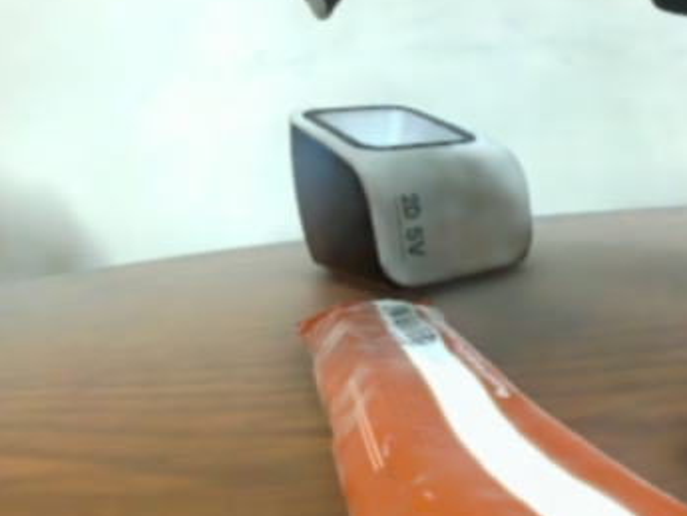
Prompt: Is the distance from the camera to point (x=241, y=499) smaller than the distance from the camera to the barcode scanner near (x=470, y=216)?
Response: Yes

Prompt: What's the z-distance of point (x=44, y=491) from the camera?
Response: Roughly 11.4 cm from the viewpoint.

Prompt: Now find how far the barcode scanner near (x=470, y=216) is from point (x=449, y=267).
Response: It's about 2.6 cm.

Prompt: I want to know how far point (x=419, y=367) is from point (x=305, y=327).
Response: It comes to 7.7 cm.

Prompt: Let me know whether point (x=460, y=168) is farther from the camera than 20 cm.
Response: Yes

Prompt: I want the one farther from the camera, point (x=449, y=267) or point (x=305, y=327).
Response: The farther one is point (x=449, y=267).

